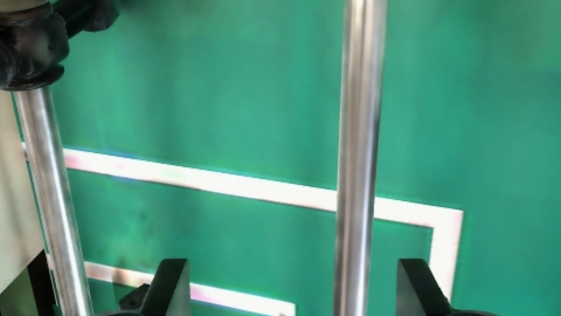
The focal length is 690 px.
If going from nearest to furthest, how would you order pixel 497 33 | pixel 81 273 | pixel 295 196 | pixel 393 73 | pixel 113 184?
1. pixel 497 33
2. pixel 393 73
3. pixel 81 273
4. pixel 295 196
5. pixel 113 184

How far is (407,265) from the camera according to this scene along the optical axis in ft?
0.55

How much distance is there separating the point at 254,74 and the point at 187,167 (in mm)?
77

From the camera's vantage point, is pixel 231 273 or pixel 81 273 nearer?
pixel 81 273

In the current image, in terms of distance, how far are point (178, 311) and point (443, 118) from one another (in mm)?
213

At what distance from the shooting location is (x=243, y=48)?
35.0cm

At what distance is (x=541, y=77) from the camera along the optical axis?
31.2 cm

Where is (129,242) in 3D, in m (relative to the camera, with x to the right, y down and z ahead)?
(-0.097, 0.054, 0.442)

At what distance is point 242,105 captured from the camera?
36.7 cm

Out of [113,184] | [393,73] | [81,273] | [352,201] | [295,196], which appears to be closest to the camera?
[352,201]

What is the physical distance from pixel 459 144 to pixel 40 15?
0.20 metres

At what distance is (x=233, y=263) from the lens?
425 mm

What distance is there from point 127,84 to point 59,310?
204mm

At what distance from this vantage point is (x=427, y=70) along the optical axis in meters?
0.33

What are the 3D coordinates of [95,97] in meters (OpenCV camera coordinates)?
(-0.106, -0.034, 0.393)

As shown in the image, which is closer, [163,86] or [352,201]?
[352,201]

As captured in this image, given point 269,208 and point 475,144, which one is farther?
point 269,208

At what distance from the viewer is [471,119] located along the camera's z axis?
13.08 inches

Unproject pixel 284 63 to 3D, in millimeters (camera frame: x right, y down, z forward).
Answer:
(2, -48, 347)

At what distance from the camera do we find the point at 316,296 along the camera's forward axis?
1.371ft

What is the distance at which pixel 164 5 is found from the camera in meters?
0.35

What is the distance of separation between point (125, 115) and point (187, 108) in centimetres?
4.0

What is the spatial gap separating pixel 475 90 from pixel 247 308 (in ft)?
0.68
